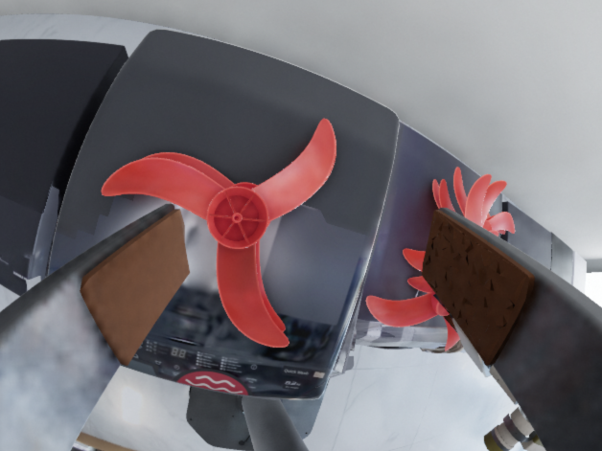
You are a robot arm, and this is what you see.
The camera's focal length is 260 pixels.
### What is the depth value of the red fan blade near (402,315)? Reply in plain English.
From the lens, the red fan blade near (402,315) is about 489mm away.

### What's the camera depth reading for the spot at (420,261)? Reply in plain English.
The spot at (420,261) has a depth from the camera of 608mm.

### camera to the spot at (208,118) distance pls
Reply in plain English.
The distance between the lens and the spot at (208,118) is 371mm.

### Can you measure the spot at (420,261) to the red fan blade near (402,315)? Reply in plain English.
The estimated distance from the red fan blade near (402,315) to the spot at (420,261) is 176mm.

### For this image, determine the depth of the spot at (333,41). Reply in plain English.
The spot at (333,41) lies at roughly 1267mm from the camera.

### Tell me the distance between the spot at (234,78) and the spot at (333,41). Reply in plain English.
The segment joining the spot at (234,78) and the spot at (333,41) has a length of 1242mm.

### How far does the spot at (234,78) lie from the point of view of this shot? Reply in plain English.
Measured from the camera, the spot at (234,78) is 383mm away.

